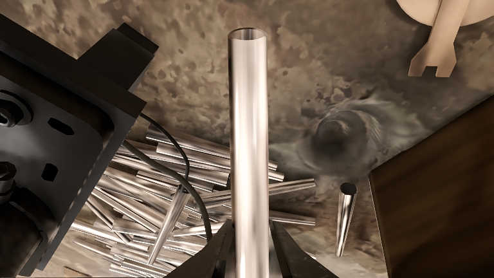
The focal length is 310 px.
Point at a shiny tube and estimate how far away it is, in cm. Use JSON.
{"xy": [255, 242], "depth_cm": 12.6}
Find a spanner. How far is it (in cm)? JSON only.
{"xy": [442, 29], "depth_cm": 24.1}
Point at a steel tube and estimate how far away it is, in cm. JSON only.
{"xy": [345, 203], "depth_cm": 38.3}
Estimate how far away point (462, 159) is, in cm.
27.6
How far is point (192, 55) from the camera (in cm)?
30.7
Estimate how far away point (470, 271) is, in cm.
22.6
